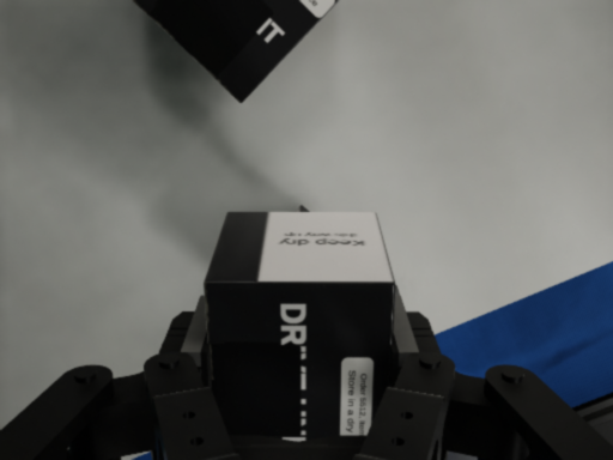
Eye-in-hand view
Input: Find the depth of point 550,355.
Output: 21.6 inches
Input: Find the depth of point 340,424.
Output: 7.6 inches
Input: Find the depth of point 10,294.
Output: 12.8 inches
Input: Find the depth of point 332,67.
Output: 11.4 inches
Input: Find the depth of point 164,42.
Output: 11.3 inches
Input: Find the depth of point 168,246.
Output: 12.5 inches
